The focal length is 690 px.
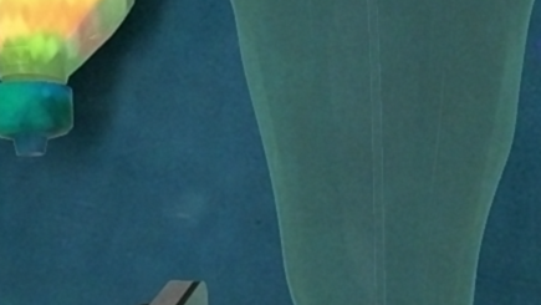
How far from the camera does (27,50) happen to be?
8.85 inches

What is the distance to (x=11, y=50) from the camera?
224mm

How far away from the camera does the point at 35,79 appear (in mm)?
237

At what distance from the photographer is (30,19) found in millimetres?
220

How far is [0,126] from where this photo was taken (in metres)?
0.225

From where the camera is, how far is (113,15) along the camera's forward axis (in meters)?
0.236

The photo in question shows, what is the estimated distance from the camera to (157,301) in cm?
13.8
